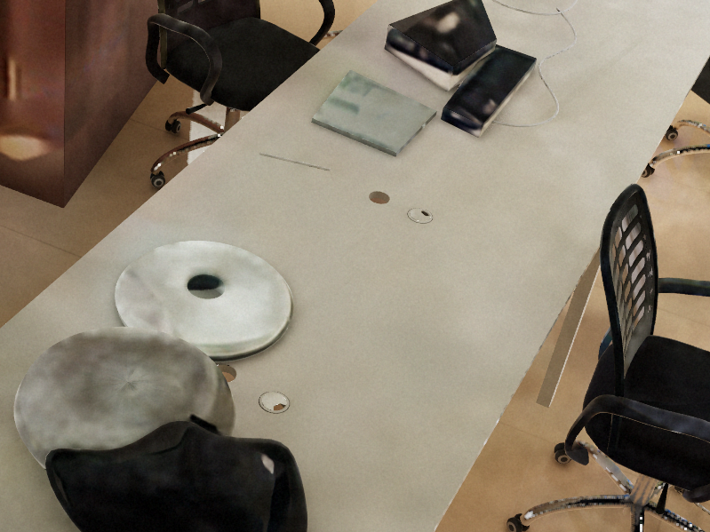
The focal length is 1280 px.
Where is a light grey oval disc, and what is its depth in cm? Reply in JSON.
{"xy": [123, 398], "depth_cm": 238.5}
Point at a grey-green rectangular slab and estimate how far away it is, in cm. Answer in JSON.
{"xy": [394, 144], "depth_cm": 339.0}
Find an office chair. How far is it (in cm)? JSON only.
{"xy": [654, 403], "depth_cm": 311.1}
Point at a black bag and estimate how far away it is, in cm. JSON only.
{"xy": [229, 523], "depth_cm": 222.9}
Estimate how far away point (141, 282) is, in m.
2.809
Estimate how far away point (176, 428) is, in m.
2.336
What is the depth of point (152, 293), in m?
2.781
